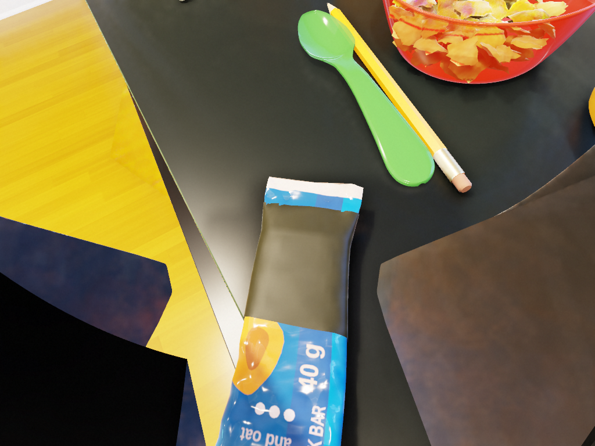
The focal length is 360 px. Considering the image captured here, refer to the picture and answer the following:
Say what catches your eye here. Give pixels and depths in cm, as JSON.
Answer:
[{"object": "yellow pencil", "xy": [427, 137], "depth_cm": 18.5}, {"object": "yellow flakes", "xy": [482, 11], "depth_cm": 20.3}, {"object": "green spoon", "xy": [397, 155], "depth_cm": 18.1}, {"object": "snack packet", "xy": [311, 369], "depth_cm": 12.6}]

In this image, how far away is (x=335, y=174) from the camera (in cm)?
18.8

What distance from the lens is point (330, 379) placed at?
0.12 metres

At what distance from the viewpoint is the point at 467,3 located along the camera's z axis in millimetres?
209

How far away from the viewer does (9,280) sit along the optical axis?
0.01 meters

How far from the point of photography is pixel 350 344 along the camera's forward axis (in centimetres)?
14.3

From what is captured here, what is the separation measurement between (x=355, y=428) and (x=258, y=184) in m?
0.12

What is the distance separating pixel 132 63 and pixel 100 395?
297 mm

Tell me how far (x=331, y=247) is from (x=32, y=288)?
0.11 m

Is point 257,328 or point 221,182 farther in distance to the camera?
point 221,182

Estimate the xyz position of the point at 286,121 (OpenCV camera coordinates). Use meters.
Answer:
(-0.007, -0.060, 0.213)

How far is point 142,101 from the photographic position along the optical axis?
23.9 centimetres

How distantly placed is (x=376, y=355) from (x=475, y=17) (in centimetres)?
20.1

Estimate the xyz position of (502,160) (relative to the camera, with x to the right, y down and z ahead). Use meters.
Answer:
(0.103, -0.031, 0.180)

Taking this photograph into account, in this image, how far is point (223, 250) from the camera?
17.3 cm

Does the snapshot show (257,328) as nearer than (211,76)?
Yes

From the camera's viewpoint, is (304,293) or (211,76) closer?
(304,293)

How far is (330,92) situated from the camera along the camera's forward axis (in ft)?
0.73
